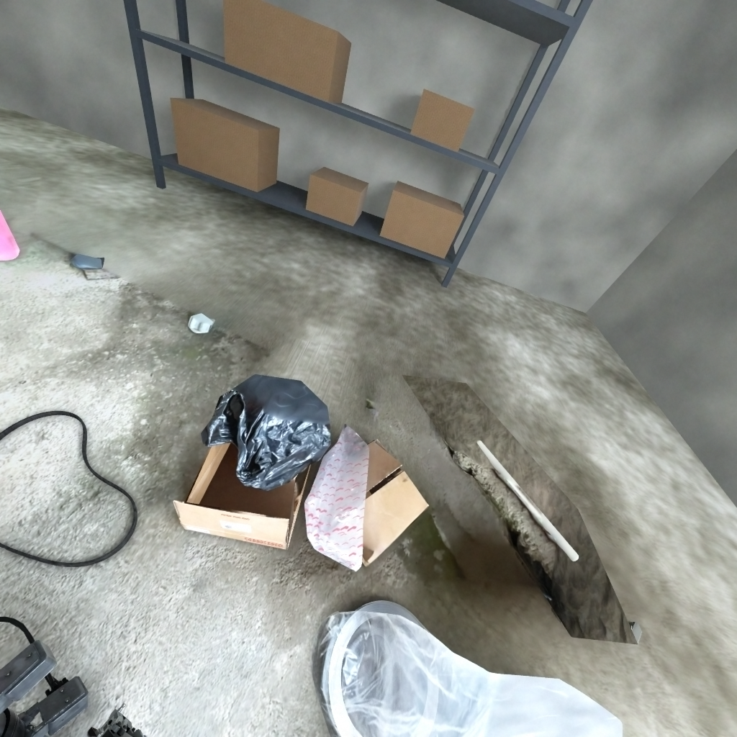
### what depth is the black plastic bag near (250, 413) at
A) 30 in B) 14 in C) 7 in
A)

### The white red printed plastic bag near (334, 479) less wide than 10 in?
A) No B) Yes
B)

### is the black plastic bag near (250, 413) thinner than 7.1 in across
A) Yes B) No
B)

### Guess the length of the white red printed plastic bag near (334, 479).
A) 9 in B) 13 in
B)

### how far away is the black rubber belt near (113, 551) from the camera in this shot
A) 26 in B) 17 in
A)

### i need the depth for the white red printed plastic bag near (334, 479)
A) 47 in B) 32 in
B)

